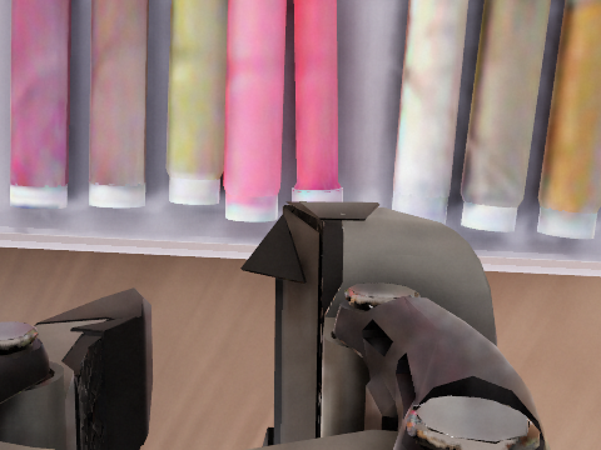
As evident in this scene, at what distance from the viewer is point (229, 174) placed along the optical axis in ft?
0.557

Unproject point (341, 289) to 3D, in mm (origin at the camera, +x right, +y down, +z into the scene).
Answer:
(5, 8, 87)

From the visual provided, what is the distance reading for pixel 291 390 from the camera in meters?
0.106

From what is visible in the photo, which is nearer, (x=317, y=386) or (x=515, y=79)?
(x=317, y=386)

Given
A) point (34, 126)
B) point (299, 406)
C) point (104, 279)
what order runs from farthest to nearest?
point (104, 279) > point (34, 126) > point (299, 406)

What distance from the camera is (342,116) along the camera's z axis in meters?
0.178

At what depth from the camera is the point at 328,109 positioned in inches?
6.65

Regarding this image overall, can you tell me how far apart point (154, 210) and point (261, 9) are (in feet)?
0.180

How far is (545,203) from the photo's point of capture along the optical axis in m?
0.176

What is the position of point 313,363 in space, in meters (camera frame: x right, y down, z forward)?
(0.002, 0.018, 0.096)

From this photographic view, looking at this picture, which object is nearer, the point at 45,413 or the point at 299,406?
the point at 45,413

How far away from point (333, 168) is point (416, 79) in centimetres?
2.7

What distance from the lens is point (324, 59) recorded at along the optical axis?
0.167 metres

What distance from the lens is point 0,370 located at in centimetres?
7.2

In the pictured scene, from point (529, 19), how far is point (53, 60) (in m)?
0.106

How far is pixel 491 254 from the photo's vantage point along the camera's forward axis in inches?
7.29
